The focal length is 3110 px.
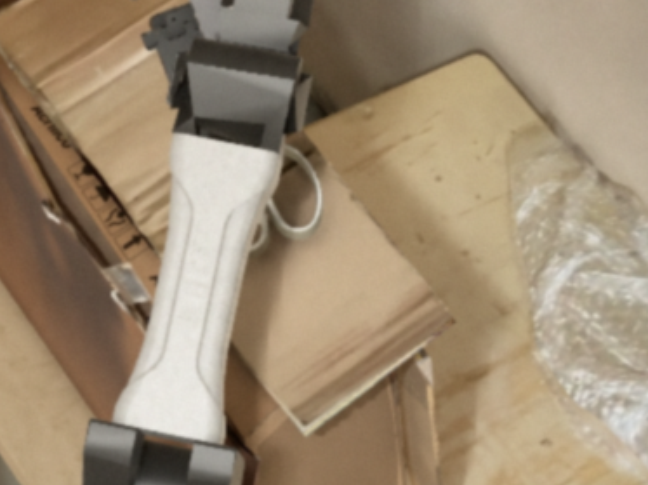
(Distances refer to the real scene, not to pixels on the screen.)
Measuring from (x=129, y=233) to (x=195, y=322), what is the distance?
312mm

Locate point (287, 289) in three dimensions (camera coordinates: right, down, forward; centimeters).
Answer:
(-2.5, 3.2, 210.2)

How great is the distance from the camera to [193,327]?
6.067 ft

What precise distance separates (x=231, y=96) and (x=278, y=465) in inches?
13.52

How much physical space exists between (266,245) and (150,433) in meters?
0.261

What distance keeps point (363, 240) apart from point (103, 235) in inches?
7.30

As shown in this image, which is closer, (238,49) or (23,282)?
(238,49)

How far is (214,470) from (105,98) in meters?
0.447

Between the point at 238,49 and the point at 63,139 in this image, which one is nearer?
the point at 238,49

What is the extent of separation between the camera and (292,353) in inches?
81.81

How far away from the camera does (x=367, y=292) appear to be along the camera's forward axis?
6.864 feet

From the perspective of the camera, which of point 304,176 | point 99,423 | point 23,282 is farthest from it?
point 23,282

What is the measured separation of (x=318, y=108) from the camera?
2.966 m

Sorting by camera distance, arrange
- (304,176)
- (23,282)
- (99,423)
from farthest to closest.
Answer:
1. (23,282)
2. (304,176)
3. (99,423)

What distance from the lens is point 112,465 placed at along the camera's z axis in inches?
72.48

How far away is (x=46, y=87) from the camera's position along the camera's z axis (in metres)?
2.216

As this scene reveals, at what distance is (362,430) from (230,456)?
0.337 m

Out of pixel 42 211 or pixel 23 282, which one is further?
pixel 23 282

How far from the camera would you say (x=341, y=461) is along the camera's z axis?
7.116 feet

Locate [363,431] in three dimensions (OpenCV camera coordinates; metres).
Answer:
(0.028, 0.132, 2.165)

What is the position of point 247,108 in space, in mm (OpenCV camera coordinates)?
(-46, -80, 1871)

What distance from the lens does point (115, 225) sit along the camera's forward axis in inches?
84.94

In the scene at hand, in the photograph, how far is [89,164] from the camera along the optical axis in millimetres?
2177
